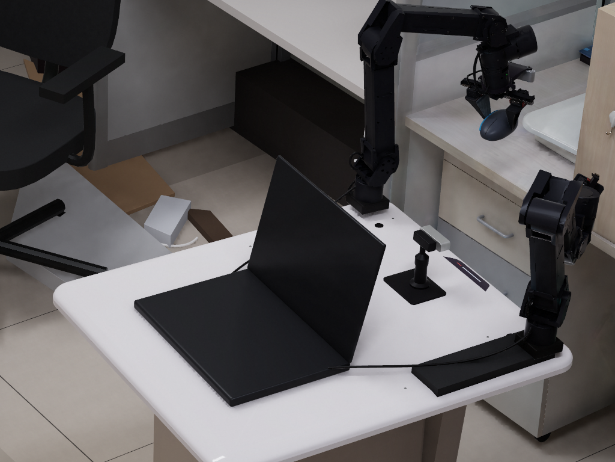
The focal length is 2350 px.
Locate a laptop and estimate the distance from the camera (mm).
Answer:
(268, 340), 4450 mm

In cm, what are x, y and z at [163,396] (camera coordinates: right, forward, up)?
(-26.4, 431.6, -30.3)

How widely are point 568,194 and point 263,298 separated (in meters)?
0.68

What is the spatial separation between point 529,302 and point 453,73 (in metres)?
1.09

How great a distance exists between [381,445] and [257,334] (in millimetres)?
368

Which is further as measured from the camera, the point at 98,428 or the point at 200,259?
the point at 98,428

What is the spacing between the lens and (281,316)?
4526 mm

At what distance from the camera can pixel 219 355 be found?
440.1cm

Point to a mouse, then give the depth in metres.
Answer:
(492, 131), 4.928 metres

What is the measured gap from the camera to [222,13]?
6573 millimetres

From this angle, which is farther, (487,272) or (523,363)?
(487,272)

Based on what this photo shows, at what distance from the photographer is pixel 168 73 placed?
6.55 m

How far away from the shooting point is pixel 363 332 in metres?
4.53

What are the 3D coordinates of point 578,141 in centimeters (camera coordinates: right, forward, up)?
(59.4, 515.3, 19.7)

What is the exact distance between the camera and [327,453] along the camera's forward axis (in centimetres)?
455.7

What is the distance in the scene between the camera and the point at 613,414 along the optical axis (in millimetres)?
5674

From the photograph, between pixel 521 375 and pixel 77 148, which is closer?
pixel 521 375

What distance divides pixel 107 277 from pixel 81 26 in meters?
1.31

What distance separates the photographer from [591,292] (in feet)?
17.64
